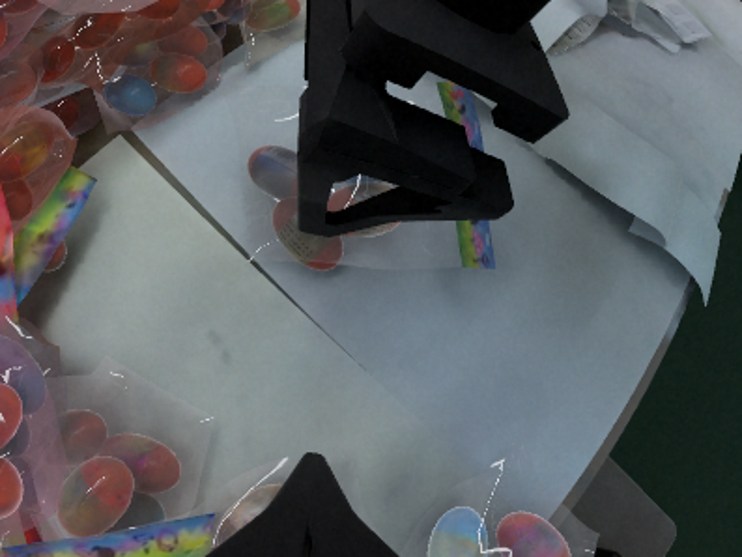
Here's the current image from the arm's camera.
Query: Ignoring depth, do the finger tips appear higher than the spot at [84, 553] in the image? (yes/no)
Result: yes
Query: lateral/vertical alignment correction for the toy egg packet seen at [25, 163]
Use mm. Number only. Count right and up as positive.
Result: [-159, 72]
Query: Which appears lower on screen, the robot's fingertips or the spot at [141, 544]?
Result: the spot at [141, 544]
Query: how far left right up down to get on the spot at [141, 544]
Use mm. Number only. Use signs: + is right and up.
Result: [-75, -78]
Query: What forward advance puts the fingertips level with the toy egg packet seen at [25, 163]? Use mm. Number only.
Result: 129
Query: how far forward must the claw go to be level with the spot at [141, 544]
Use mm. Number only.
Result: 32
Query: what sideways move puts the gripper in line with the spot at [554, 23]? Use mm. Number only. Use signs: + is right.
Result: 202
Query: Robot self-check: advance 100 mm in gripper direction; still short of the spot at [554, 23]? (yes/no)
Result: yes
